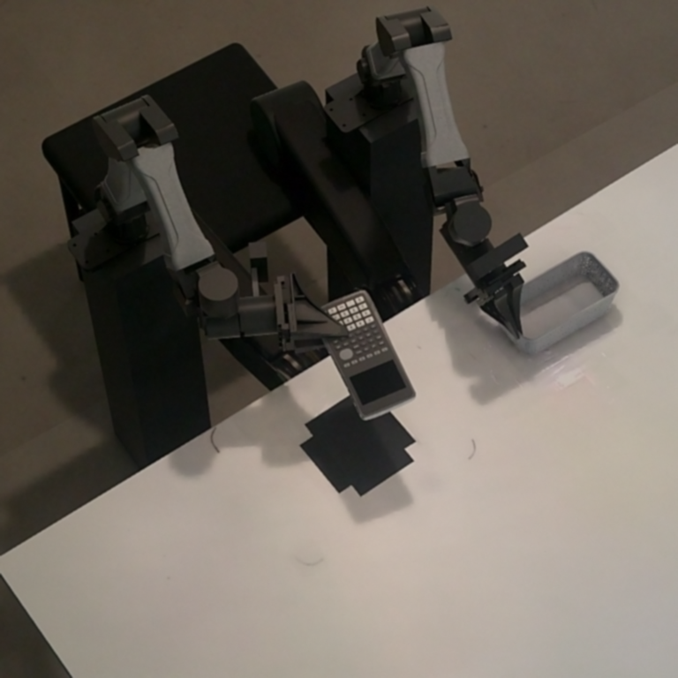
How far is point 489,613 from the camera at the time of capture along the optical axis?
3053mm

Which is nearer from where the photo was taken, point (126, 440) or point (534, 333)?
point (534, 333)

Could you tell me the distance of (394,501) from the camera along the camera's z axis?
10.340 ft

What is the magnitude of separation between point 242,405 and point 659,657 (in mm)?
1320

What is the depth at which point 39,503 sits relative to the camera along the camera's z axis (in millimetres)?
4011

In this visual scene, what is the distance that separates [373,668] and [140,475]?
18.42 inches

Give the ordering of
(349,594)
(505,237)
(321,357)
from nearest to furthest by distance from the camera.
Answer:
(349,594) < (321,357) < (505,237)

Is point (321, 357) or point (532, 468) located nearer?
point (532, 468)

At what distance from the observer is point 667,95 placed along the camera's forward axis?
177.80 inches

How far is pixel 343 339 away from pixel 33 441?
3.872 ft

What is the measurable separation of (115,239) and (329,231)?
44.2cm

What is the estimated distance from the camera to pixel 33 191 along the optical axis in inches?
173.27

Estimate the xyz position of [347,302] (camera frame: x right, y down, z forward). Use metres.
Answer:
(0.012, -0.054, 3.104)

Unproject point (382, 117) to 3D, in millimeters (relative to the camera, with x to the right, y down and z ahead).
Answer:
(74, -376, 3600)

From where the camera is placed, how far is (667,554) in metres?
3.100

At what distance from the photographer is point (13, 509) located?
13.138ft

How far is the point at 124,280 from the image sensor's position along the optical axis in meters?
3.446
